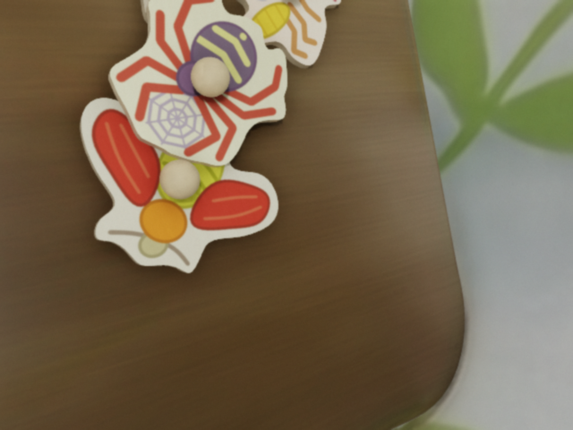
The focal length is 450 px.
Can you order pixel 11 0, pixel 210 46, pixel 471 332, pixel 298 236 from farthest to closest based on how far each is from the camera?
1. pixel 471 332
2. pixel 298 236
3. pixel 210 46
4. pixel 11 0

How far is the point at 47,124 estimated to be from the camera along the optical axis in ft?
0.447

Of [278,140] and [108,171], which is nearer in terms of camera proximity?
[108,171]

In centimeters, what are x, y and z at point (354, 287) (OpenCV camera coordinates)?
(2.8, 3.0, 18.9)

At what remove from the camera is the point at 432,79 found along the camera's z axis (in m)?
0.257

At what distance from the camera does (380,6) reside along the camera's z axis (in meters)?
0.209

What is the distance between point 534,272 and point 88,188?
18.5 centimetres

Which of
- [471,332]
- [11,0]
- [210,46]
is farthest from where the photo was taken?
[471,332]

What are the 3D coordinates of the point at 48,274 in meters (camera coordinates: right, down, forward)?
(-0.070, 0.018, 0.133)

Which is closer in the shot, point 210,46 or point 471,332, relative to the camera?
point 210,46

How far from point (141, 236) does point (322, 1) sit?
12.1 cm

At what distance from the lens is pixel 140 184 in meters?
0.145

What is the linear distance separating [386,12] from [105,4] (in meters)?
0.126

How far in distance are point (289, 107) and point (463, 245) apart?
12.0cm

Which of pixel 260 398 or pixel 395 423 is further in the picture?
pixel 395 423

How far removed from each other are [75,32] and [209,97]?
0.045m

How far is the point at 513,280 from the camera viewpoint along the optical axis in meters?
0.209

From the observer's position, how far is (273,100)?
0.552 feet

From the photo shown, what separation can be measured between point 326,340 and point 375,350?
1.03 inches

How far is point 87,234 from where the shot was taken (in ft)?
0.457

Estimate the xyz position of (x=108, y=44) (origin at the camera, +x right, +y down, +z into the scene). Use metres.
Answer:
(-0.058, -0.055, 0.147)

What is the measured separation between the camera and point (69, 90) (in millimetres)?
140

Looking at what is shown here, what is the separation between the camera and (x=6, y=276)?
128 mm
